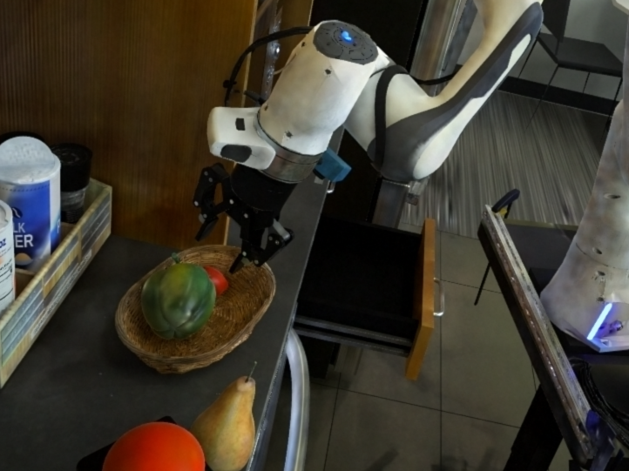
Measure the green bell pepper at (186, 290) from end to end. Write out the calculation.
True span ≈ 9.1 cm
Opposite edges: (150, 328), (206, 270)
Span in pixels = sqrt((206 - 150)^2 + (328 - 270)^2) = 81 px
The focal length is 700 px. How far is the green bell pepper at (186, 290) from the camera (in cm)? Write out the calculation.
Depth = focal length * true span / span in pixels = 700 * 9.1 / 81 = 78.6 cm
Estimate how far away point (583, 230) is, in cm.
111.2
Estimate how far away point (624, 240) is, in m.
1.06
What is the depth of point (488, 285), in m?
2.54
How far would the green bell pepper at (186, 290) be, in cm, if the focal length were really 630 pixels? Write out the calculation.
Depth = focal length * true span / span in pixels = 630 * 9.1 / 81 = 70.8 cm
